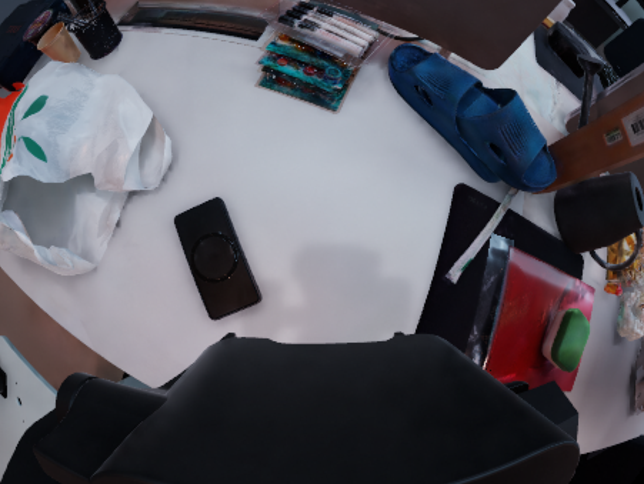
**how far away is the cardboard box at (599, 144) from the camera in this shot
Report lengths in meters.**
About 0.244 meters from the camera.

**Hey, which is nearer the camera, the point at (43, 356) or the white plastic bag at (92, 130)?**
Should be the white plastic bag at (92, 130).

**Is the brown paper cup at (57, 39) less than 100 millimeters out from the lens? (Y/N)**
N

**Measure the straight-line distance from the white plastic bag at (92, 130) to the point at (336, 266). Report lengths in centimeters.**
My estimate is 38.8 centimeters.

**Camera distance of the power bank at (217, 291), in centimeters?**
About 31.5 centimeters.

